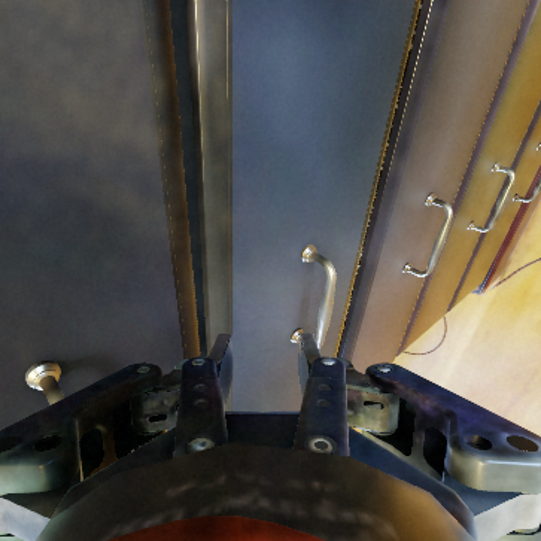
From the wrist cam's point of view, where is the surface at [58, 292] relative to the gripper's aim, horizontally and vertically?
left 10.2 cm / up 2.9 cm
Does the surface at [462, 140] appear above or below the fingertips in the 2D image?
above
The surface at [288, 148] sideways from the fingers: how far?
right 1.5 cm
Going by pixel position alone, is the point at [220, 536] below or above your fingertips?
below
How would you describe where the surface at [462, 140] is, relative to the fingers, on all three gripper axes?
right 22.6 cm / up 15.2 cm / forward 28.3 cm
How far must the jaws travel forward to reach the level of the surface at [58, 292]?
about 0.7 cm
